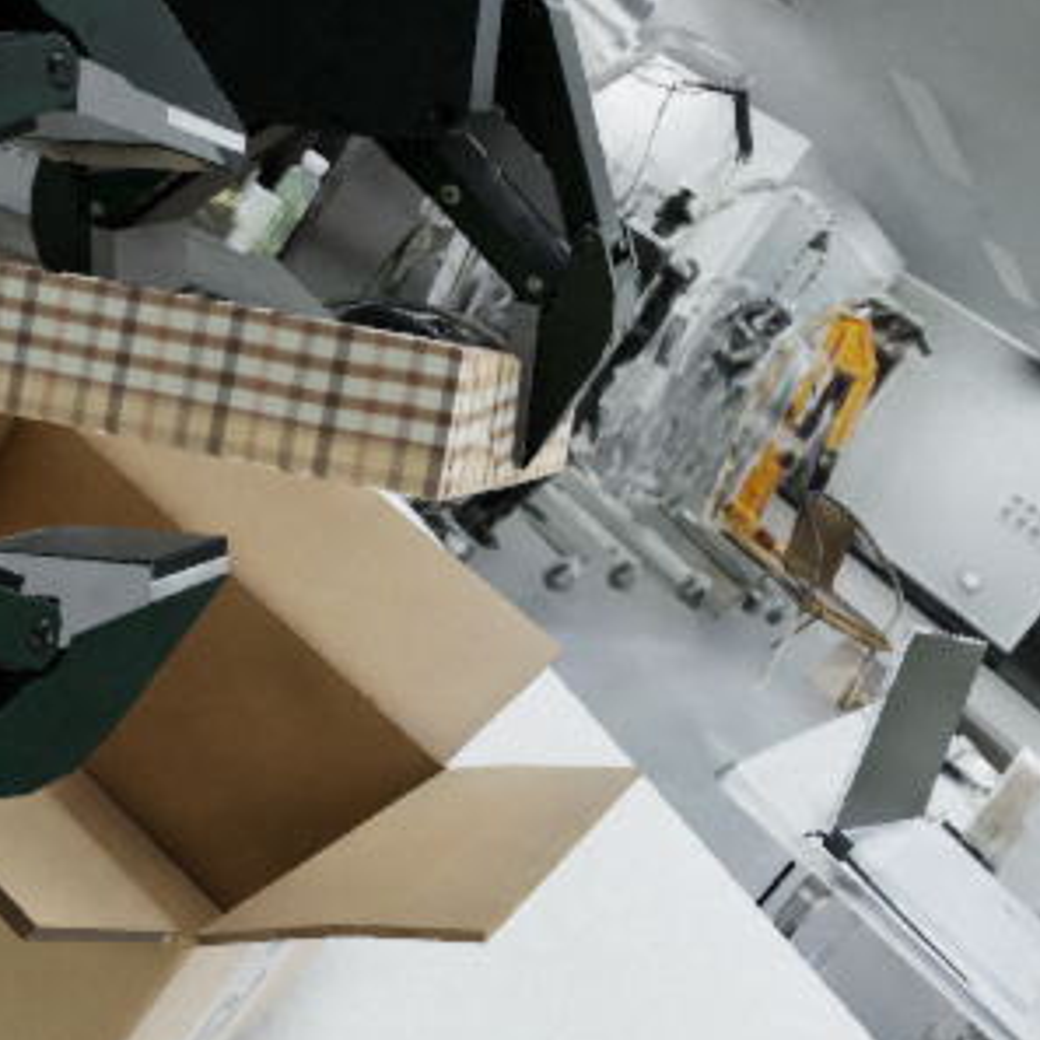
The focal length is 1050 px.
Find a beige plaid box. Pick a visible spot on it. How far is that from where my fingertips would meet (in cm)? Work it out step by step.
Where the fingertips would meet: pixel (153, 351), depth: about 15.8 cm
Beige plaid box: pixel (36, 358), depth: about 20.6 cm
Ahead = object depth - fingertip depth = 20.6 - 15.8 = 4.8 cm
Right of the fingertips: about -4.6 cm
Down from the fingertips: about -0.1 cm
Straight-line distance = sqrt(ahead^2 + right^2 + down^2) = sqrt(4.8^2 + (-4.6)^2 + (-0.1)^2) = 6.6 cm
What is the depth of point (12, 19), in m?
0.114
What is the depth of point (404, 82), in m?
0.204
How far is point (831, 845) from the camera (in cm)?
110.6
